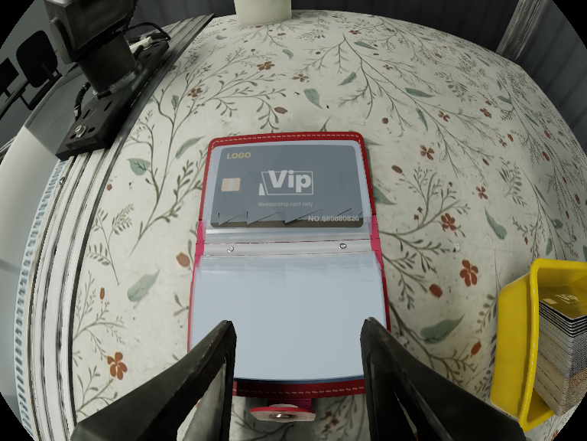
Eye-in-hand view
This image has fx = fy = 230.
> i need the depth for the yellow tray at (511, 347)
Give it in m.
That's 0.077 meters.
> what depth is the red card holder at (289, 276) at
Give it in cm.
11.1 centimeters.
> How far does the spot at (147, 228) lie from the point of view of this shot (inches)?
Depth: 5.4 inches.
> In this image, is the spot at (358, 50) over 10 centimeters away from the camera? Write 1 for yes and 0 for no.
1
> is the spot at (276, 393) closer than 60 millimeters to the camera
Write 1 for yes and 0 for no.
0
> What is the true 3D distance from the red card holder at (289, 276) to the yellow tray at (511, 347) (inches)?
About 5.4 inches.
